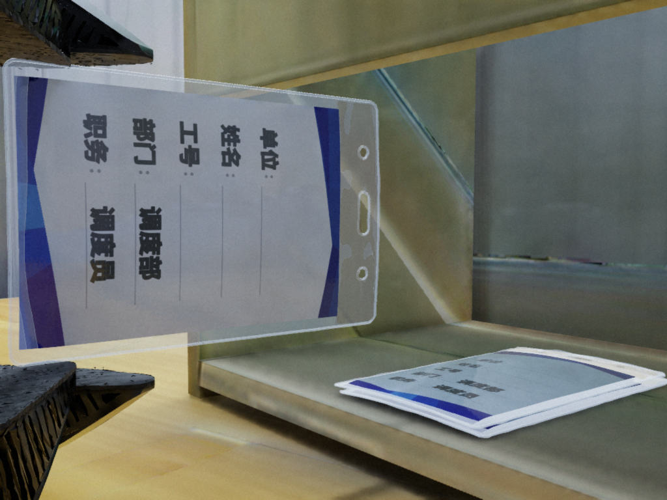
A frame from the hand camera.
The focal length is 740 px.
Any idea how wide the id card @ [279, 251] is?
about 2.9 inches
